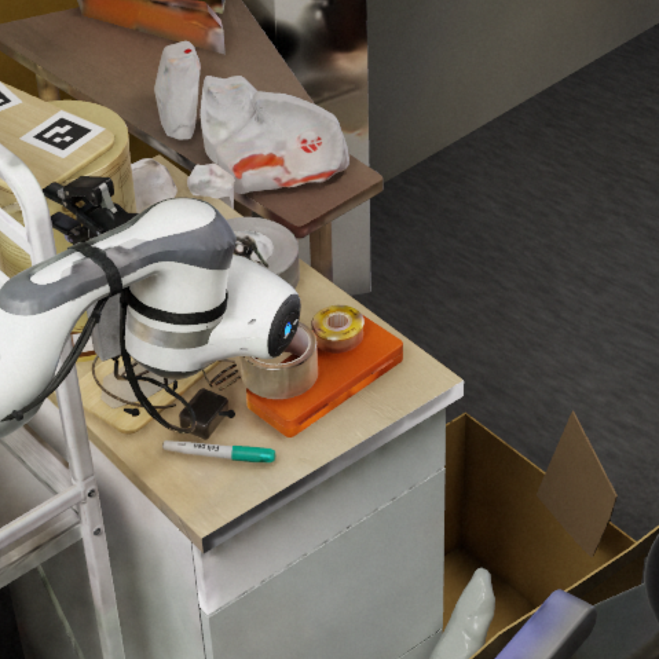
sensor-to-orange flat box at 380,354 distance:
2.0 m
depth to the white plastic bag at 303,134:
2.4 m
which nearer the point at 240,157 vs the point at 319,340:
The point at 319,340
distance from the orange flat box at 380,354 to the white plastic bag at 303,134:
0.5 m
real distance the point at 209,429 to the orange carton at 185,28:
1.0 m
the orange carton at 185,28 camera depth:
2.8 m
foreground pick, the point at 551,475 vs the point at 209,429:
The point at 209,429
3D distance between the point at 406,564 and the point at 132,323:
0.7 m
